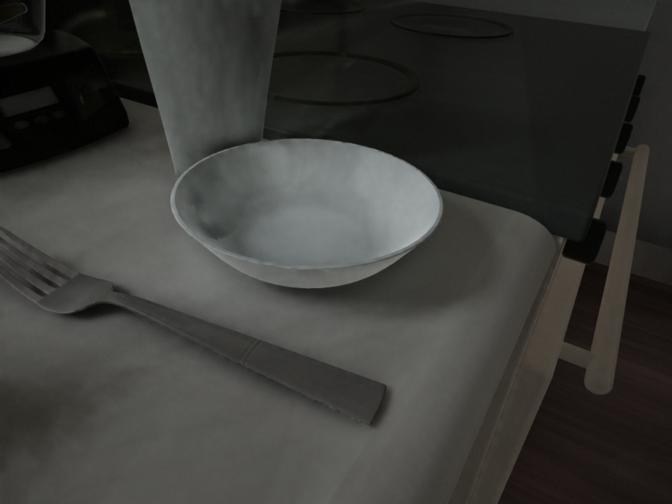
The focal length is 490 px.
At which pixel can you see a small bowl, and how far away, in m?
(357, 228), 0.279 m

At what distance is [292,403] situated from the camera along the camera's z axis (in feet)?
0.60

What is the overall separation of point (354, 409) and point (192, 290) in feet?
0.33

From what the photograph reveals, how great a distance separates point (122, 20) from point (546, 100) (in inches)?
21.39

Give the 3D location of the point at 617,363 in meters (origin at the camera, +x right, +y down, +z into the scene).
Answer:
(0.836, 0.330, 1.464)

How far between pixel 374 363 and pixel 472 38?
0.66m

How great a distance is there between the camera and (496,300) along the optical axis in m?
0.24

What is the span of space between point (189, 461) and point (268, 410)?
32mm

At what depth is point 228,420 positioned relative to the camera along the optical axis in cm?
17.6

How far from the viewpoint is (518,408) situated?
40.7 centimetres

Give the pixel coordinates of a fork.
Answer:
[227,342]

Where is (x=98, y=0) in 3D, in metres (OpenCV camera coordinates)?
(-0.298, -0.316, 0.619)

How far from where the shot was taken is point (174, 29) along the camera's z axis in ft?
0.82

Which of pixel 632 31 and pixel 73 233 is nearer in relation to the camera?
pixel 73 233

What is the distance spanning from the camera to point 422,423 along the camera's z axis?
0.595 ft

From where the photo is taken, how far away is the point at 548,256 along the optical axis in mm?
298

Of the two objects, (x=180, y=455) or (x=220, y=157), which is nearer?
(x=180, y=455)

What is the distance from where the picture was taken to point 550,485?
3.721 feet

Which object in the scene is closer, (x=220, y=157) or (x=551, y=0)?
(x=220, y=157)
